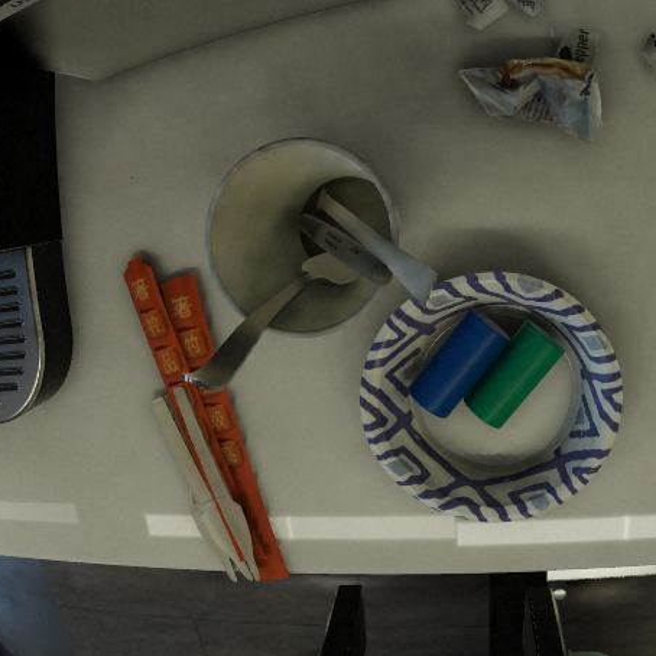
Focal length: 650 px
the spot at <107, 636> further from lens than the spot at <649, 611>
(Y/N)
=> Y
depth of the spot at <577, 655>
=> The camera is 13.1 cm from the spot at <577, 655>.
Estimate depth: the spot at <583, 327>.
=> It's about 33.4 cm away.
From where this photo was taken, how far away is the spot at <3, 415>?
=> The spot at <3, 415> sits about 43.0 cm away.
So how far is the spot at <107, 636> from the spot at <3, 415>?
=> Roughly 151.0 cm.
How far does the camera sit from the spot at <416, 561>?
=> The depth is 42.4 cm.
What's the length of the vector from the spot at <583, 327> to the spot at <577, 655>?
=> Approximately 23.3 cm.
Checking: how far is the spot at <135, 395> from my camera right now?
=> Approximately 44.8 cm.
